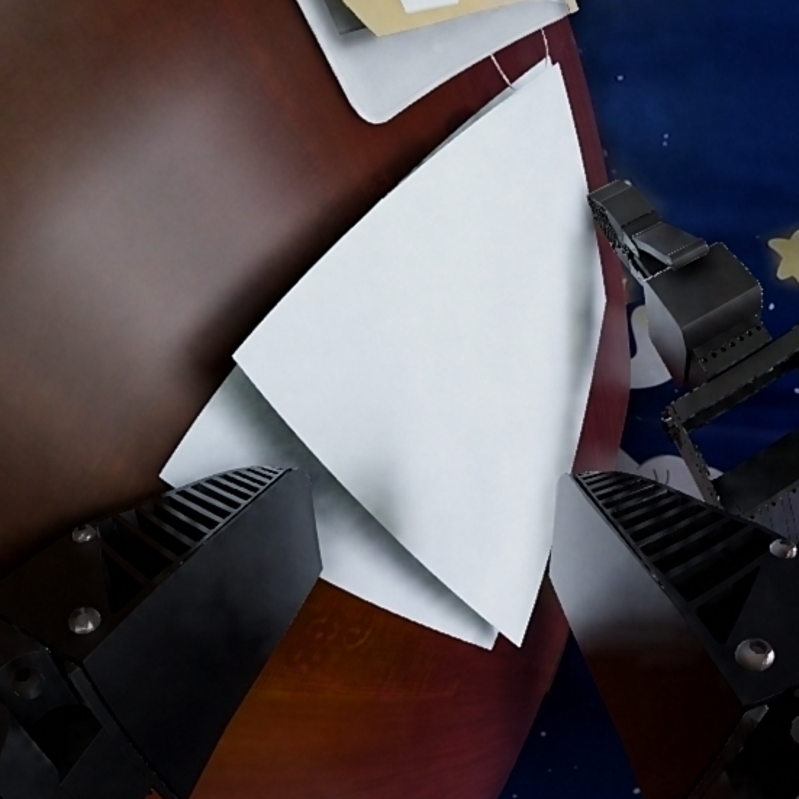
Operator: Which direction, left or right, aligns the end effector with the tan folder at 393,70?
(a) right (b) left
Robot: b
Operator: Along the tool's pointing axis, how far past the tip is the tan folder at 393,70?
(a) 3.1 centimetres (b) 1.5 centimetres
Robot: a
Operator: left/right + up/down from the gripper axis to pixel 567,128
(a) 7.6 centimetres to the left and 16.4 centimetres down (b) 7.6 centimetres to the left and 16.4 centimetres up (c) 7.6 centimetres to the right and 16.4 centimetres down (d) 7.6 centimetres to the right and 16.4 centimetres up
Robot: d
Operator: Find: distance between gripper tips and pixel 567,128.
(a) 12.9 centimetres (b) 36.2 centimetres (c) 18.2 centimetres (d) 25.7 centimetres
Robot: d
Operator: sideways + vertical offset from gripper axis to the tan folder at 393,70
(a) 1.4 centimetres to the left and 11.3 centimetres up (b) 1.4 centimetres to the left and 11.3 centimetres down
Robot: a
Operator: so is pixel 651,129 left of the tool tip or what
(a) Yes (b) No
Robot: b
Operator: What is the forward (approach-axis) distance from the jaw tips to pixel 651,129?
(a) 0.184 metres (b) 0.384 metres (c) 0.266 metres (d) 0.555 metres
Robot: c
